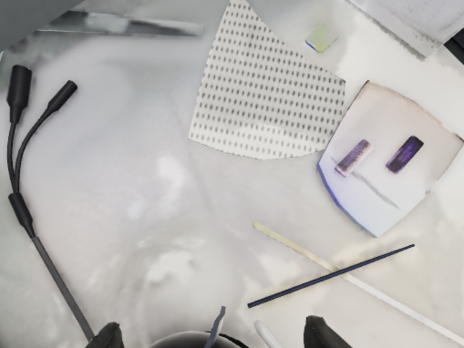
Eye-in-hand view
- Which way should you move, and how far in each direction, so you point directly at the long thin white stick @ (450,335)?
- right 195 mm, down 111 mm
- Please tell me the depth of the small purple block @ (345,167) as seen from the camera.
- 236 mm
- Estimate the straight-line distance from the gripper tips to the thin dark stick @ (329,277).
- 165 mm
- The dotted sheet @ (242,73): does the gripper go up or down in its camera picture to point straight at it?
- up
- Could you estimate how far the dotted sheet @ (242,73) is from the camera?
- 265 mm
- What left/right and up/down correction puts the small purple block @ (345,167) dead ahead of the jaws?
- right 121 mm, up 2 mm
- In the gripper frame, what is the left/right and up/down move toward pixel (162,66)?
- left 41 mm, up 79 mm
- What's the straight-line gap from fingertip to pixel (357,5)?
- 343 mm
